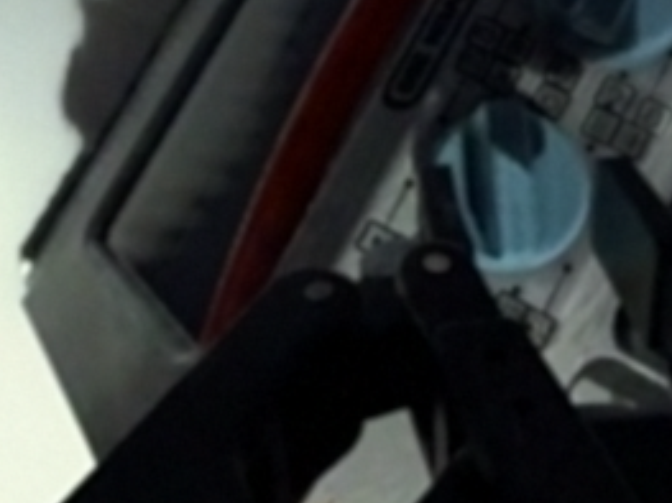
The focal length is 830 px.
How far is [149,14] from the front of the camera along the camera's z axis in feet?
1.627

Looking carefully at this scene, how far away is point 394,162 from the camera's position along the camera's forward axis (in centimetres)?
21.9

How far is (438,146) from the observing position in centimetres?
20.8

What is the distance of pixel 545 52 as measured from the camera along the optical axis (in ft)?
0.697

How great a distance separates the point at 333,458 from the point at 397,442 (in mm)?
89

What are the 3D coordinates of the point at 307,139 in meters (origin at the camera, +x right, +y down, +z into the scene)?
(-0.009, -0.037, 0.266)

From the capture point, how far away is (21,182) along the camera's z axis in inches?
19.44

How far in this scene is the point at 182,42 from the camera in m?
0.451

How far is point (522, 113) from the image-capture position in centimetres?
18.9

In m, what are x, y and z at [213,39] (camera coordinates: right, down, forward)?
(-0.065, -0.113, 0.436)

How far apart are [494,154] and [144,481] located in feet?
0.399

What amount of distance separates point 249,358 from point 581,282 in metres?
0.123

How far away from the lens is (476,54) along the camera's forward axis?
216mm

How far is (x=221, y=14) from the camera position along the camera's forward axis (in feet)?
1.427

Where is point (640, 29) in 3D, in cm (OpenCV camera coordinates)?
(7.5, -5.5, 19.8)
